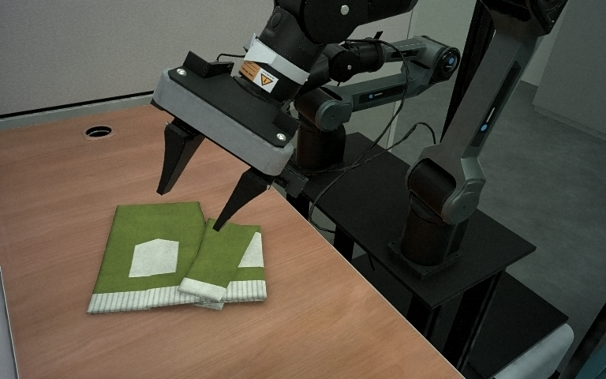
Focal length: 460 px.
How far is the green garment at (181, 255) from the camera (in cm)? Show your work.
Actual span ≈ 23.6 cm
Endpoints: (102, 258), (261, 254)
Span in the image = √((261 - 102)² + (258 - 254)²) = 159 px
Depth = focal length · actual span / span in the image = 460 · 23.6 / 159 = 68.3 cm
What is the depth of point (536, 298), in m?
1.257
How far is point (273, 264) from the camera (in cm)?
70.1
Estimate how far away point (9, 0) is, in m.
0.894
